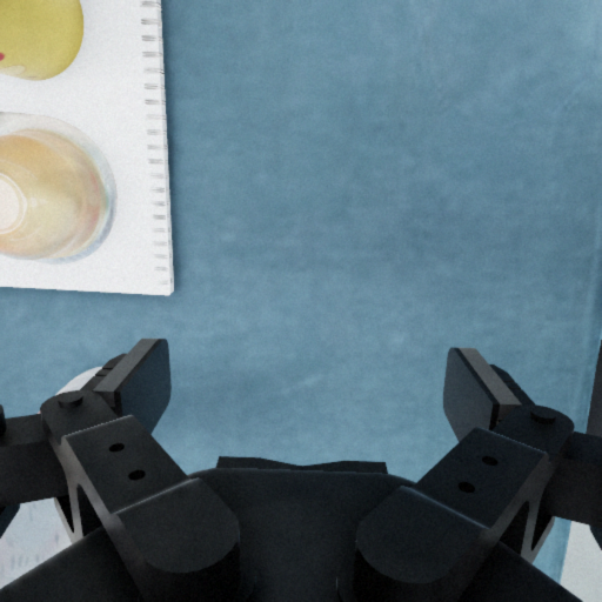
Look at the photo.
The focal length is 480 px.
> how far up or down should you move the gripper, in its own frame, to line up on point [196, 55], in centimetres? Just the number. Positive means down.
-12.0
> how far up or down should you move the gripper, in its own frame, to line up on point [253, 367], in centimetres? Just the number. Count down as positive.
+8.0
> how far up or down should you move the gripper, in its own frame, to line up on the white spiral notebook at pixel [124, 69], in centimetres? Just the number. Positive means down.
-11.1
